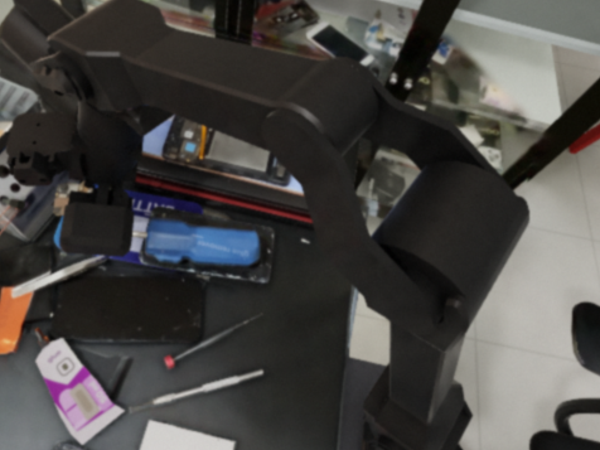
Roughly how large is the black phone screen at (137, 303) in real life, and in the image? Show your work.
True size ~ 16.7 cm
Opposite edges: (58, 301), (201, 306)
Size in pixels = sqrt((201 - 58)**2 + (306 - 301)**2) = 143 px
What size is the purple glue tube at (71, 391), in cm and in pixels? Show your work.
True size ~ 10.4 cm
Opposite edges: (39, 353), (102, 428)
Size in pixels = sqrt((102 - 39)**2 + (428 - 353)**2) = 98 px
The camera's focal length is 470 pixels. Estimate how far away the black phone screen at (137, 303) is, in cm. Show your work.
Distance from the camera = focal length * true size / size in pixels = 470 * 16.7 / 143 = 54.9 cm
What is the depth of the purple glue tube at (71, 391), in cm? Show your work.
Distance from the camera = focal length * true size / size in pixels = 470 * 10.4 / 98 = 49.9 cm
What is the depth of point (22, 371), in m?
0.511
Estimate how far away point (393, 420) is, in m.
0.378
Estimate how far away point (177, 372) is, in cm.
52.6
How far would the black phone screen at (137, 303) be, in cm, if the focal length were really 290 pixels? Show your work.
Distance from the camera = focal length * true size / size in pixels = 290 * 16.7 / 143 = 33.9 cm
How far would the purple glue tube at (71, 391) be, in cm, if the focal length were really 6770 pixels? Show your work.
Distance from the camera = focal length * true size / size in pixels = 6770 * 10.4 / 98 = 718.4 cm
